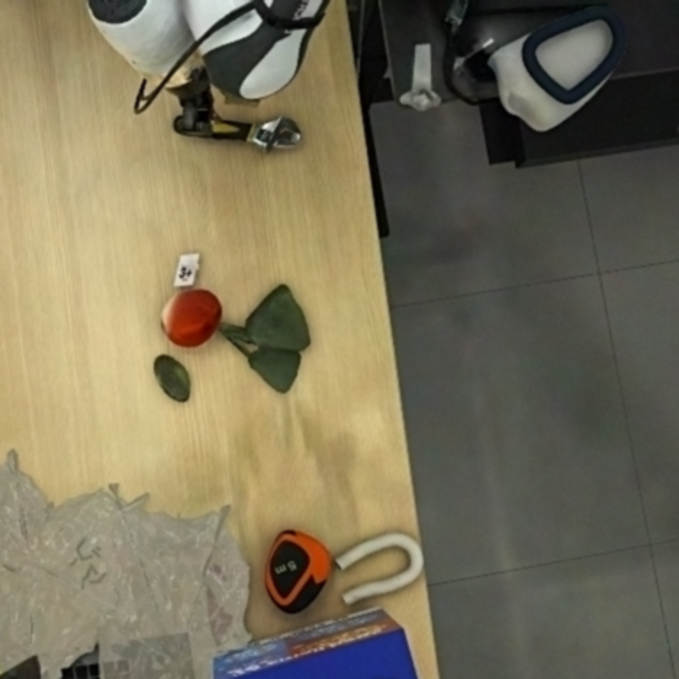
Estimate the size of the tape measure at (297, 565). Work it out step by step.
Physical span ~ 9.9 cm
Endpoints: (277, 607), (312, 537)
Apparent span = sqrt((312 - 277)**2 + (607 - 537)**2) = 78 px
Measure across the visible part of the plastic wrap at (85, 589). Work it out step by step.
Physical span ~ 24.0 cm
Endpoints: (65, 667), (113, 483)
Apparent span = sqrt((113 - 65)**2 + (667 - 483)**2) = 190 px
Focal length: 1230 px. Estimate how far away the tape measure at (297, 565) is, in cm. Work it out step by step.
Distance from the camera = focal length * physical span / apparent span = 1230 * 9.9 / 78 = 156.1 cm
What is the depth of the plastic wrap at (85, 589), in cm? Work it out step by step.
Distance from the camera = focal length * physical span / apparent span = 1230 * 24.0 / 190 = 155.4 cm
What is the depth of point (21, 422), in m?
1.59
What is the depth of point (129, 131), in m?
1.63
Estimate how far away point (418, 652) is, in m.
1.61
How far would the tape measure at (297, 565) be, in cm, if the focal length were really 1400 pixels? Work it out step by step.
Distance from the camera = focal length * physical span / apparent span = 1400 * 9.9 / 78 = 177.7 cm
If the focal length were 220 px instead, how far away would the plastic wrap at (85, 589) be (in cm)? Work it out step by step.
Distance from the camera = focal length * physical span / apparent span = 220 * 24.0 / 190 = 27.8 cm
